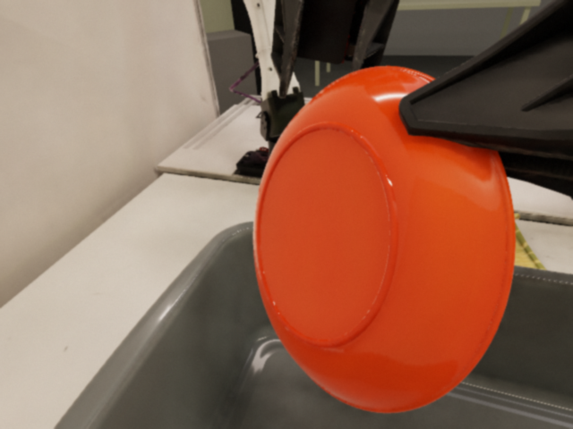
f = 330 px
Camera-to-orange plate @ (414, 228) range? 105 millimeters
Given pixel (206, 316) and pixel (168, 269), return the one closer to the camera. Pixel (206, 316)
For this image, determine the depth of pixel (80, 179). 587 millimeters
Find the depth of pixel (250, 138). 848 millimeters
